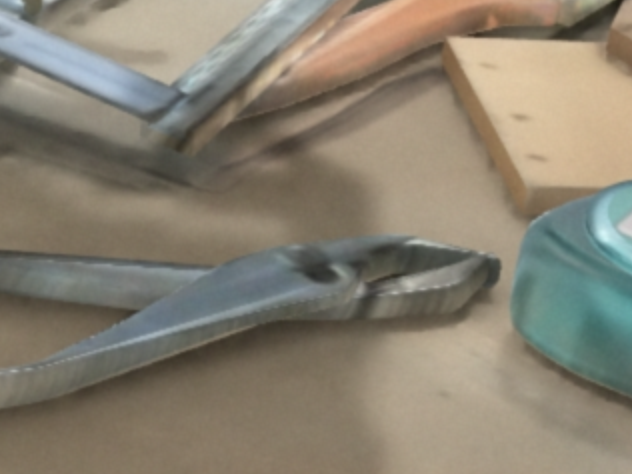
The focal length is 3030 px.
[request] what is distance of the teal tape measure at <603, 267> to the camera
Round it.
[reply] ~29 inches
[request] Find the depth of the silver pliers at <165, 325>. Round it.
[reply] ~28 inches
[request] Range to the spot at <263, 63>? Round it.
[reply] ~33 inches
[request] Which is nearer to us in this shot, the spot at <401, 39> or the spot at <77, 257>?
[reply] the spot at <77, 257>
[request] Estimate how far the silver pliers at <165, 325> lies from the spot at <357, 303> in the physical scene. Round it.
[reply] ~2 inches
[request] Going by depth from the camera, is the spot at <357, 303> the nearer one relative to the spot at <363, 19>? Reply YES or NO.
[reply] YES
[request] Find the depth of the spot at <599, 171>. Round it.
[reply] ~33 inches
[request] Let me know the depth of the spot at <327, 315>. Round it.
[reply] ~30 inches
